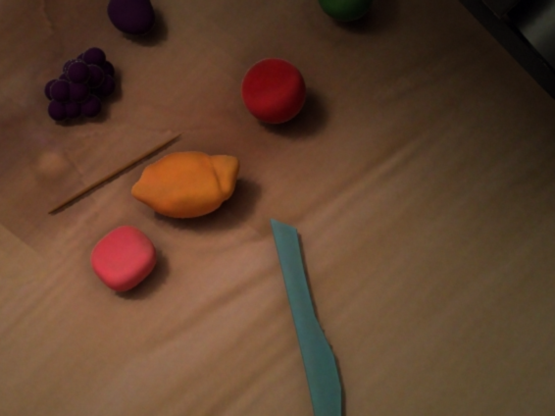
measured depth of the red ball at (276, 78): 68.1 centimetres
the red ball at (276, 78) est. width: 2.9 centimetres
spatial distance the toothpick at (149, 153) to the knife at (320, 354): 12.4 centimetres
